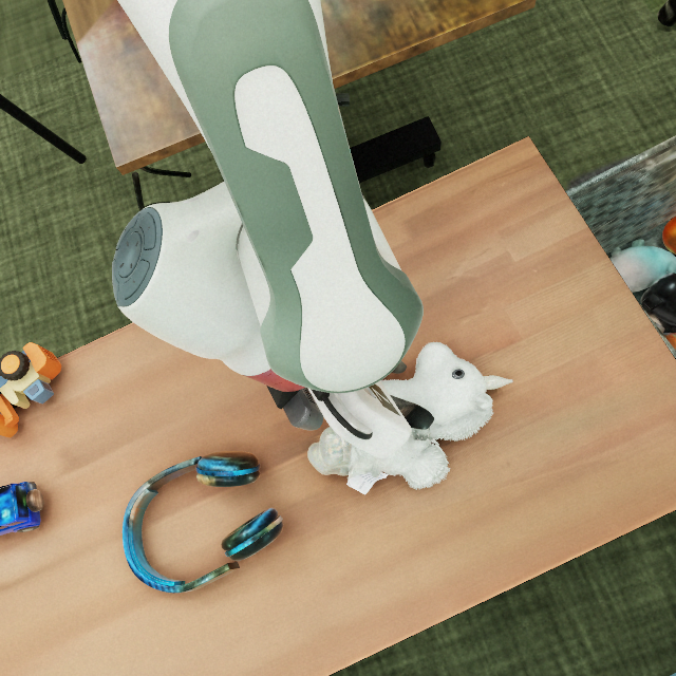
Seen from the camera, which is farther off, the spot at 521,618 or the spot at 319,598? the spot at 521,618
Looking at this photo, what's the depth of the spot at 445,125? 1.379 m
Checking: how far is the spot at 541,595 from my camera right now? 1.097 m
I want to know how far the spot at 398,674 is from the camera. 1.089 m
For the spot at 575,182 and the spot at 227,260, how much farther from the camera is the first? 0.845 m
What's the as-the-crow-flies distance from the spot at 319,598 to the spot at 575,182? 0.950 m
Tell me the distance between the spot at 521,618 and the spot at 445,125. 0.926 m
